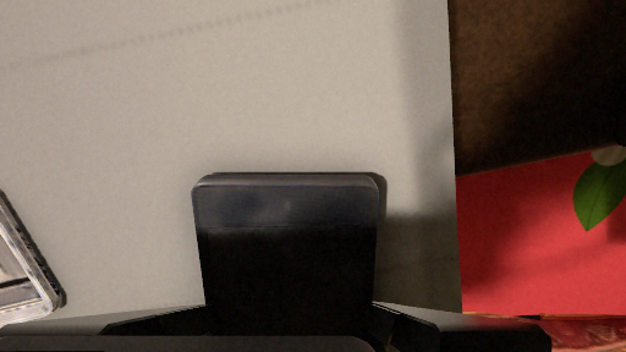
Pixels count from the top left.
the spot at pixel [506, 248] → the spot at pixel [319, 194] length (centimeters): 34.3
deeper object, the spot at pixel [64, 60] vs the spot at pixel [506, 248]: spot at pixel [506, 248]
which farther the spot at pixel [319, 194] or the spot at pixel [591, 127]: spot at pixel [591, 127]
